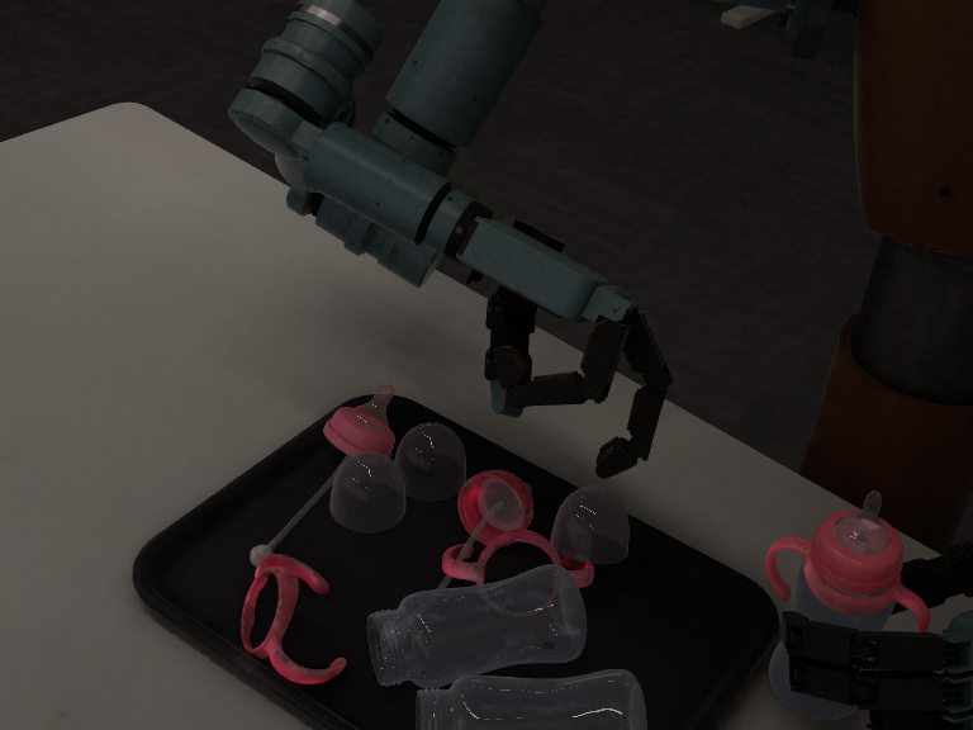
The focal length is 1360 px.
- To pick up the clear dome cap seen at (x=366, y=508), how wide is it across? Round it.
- About 2in across.
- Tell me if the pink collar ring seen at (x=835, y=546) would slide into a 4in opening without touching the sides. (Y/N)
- Y
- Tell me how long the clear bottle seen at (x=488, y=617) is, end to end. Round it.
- Estimated 6in.
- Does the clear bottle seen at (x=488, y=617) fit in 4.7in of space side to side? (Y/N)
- Y
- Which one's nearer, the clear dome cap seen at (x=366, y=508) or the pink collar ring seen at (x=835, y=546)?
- The pink collar ring.
